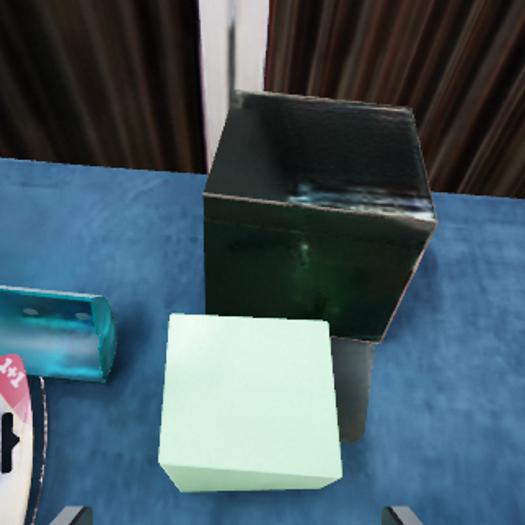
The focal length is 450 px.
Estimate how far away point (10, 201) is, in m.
0.33
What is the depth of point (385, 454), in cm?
23.6
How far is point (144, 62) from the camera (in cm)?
36.1
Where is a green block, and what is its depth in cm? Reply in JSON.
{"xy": [271, 401], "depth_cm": 17.7}
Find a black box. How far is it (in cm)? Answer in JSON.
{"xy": [304, 165], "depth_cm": 22.6}
